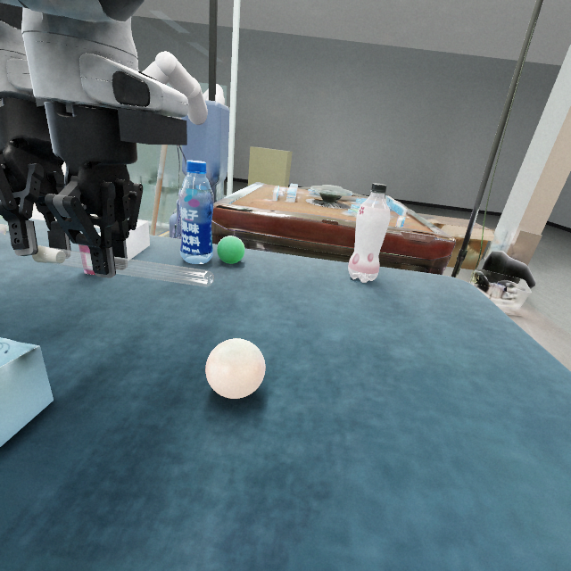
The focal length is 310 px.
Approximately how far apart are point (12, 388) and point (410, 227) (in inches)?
53.08

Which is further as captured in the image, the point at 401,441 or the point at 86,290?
the point at 86,290

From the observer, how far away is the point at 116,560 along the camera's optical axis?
0.203 m

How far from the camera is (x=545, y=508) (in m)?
0.268

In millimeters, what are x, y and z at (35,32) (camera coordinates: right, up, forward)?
(-198, 200, 245)

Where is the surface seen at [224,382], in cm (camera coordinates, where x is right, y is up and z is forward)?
(-6.1, -9.7, 31.0)

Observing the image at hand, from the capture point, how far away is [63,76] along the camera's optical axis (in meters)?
0.255

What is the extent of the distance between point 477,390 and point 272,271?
432 millimetres

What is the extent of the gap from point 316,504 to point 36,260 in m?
0.398

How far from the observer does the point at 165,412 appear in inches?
12.34

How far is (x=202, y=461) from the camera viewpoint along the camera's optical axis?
0.271 metres

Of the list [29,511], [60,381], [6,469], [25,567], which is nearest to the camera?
[25,567]

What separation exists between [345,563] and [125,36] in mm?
457

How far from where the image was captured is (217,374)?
31.2 centimetres

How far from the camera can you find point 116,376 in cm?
35.0

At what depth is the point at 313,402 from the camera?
0.349 metres

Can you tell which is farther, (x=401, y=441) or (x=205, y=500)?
(x=401, y=441)
